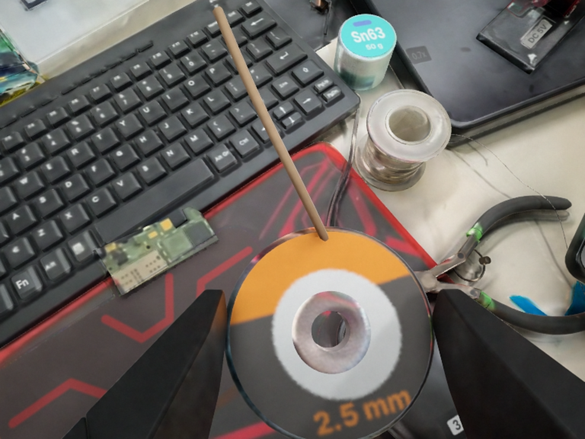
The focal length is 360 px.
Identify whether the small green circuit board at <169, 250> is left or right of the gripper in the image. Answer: left
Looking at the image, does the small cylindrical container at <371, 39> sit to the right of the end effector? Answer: yes
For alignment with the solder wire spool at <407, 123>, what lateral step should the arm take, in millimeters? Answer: right by 66 mm
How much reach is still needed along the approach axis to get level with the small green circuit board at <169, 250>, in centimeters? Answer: 11.7 cm
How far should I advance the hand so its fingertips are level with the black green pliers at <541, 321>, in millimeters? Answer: 84 mm
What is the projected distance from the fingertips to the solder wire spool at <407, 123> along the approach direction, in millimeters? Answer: 167 mm
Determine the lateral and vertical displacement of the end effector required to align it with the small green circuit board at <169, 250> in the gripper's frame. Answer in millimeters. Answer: left by 82 mm, down by 70 mm
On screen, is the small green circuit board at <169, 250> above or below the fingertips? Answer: above
